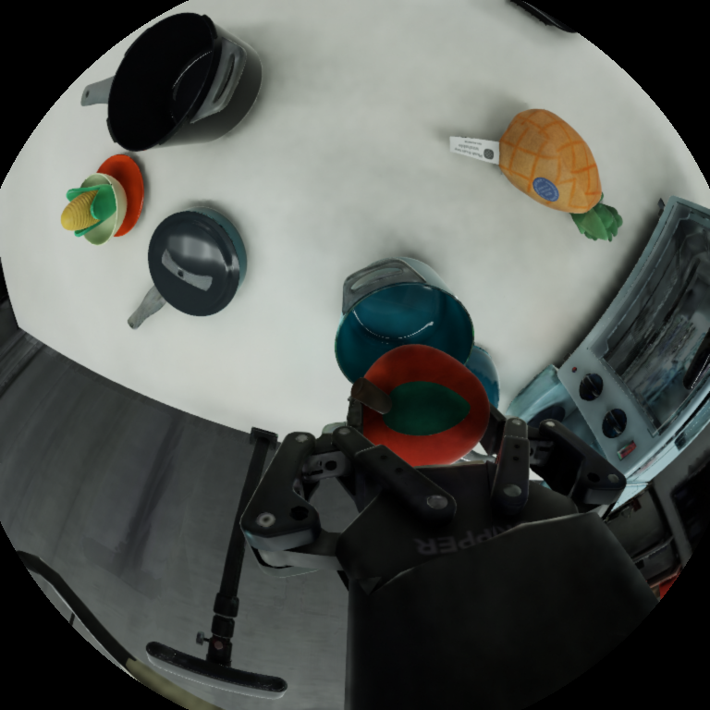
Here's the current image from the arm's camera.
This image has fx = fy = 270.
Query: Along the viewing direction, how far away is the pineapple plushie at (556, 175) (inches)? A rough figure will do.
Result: 5 in.
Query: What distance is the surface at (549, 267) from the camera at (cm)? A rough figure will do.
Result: 24 cm.
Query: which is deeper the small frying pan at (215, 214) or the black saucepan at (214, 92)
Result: The small frying pan.
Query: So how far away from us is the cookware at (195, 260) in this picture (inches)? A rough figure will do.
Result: 8 in.
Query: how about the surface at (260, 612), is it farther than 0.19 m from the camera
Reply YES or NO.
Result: YES.
